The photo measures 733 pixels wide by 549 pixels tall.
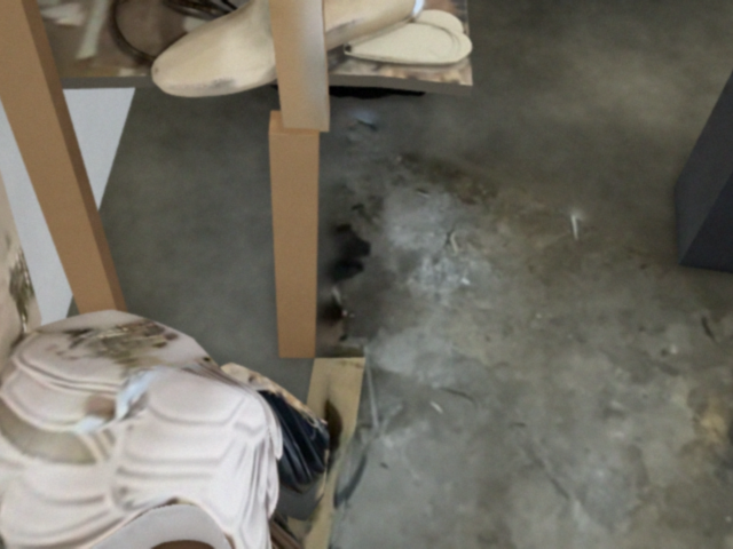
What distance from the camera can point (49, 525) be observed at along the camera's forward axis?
0.78 m

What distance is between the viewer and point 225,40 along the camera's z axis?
78.4 centimetres

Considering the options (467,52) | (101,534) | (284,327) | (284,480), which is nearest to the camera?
(101,534)

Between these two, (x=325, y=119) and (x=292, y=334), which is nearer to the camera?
(x=325, y=119)

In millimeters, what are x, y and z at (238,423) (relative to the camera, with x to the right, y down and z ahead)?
(-113, 132, 801)

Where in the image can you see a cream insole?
(438,20)

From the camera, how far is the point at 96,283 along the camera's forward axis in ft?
3.30

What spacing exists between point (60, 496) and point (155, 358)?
6.32 inches

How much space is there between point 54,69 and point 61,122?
0.05 meters

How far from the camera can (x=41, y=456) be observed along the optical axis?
798 mm

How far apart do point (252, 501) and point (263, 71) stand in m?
0.38

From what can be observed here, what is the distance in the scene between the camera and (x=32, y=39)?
726 mm

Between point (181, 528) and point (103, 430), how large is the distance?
0.391 ft

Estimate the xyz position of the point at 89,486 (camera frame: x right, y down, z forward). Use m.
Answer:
(-0.241, 0.185, 0.789)

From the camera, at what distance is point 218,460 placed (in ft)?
2.59

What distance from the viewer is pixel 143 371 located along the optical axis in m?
0.86

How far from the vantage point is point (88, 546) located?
77.5cm

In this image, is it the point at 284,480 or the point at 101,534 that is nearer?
the point at 101,534
